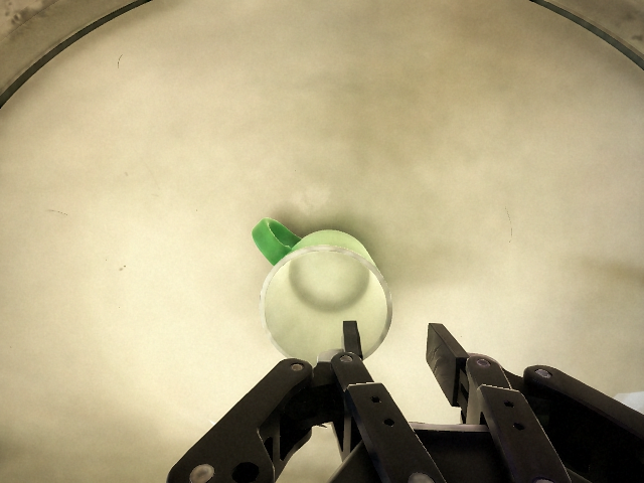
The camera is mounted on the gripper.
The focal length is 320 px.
Prompt: Does the gap between the lens and the spot at pixel <476, 454> exceed 6.7 inches?
Response: No

Prompt: which of the spot at pixel <294, 131> and the spot at pixel <362, 405> does the camera see from farther away
Use a full sentence.
Response: Ranking the spot at pixel <294, 131> and the spot at pixel <362, 405> by depth, the farther comes out as the spot at pixel <294, 131>.

Prompt: What's the distance from my viewpoint to the spot at pixel <501, 31>? Round it. Use a full sentence.
Response: The range from the camera to the spot at pixel <501, 31> is 7 inches.

Prompt: What depth would a depth sensor at the camera report for the spot at pixel <534, 357>? Round it. Use a full sentence.
Response: By my estimate, the spot at pixel <534, 357> is 10 inches from the camera.

